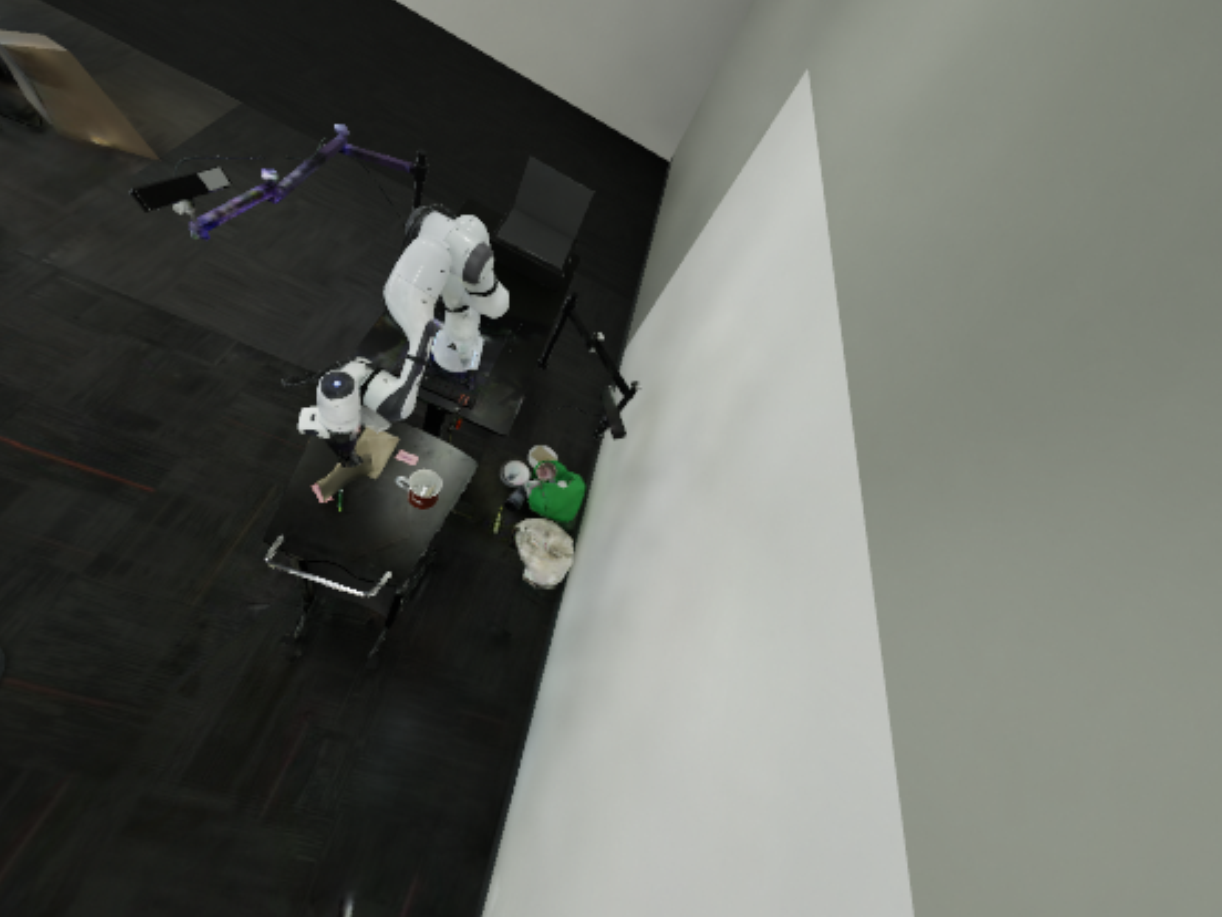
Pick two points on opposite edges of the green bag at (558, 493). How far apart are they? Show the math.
True size ≈ 32.0 cm
Edge pixels: (531, 477), (579, 505)
Size in the image = √((579 - 531)² + (505 - 477)²) = 56 px
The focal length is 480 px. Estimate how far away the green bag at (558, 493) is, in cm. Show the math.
Depth = focal length × true size / size in the image = 480 × 32.0 / 56 = 274.3 cm
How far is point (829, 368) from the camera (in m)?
1.07
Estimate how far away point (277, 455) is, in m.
2.35
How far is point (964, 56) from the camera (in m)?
1.05
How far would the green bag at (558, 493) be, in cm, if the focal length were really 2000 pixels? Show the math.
Depth = focal length × true size / size in the image = 2000 × 32.0 / 56 = 1142.9 cm
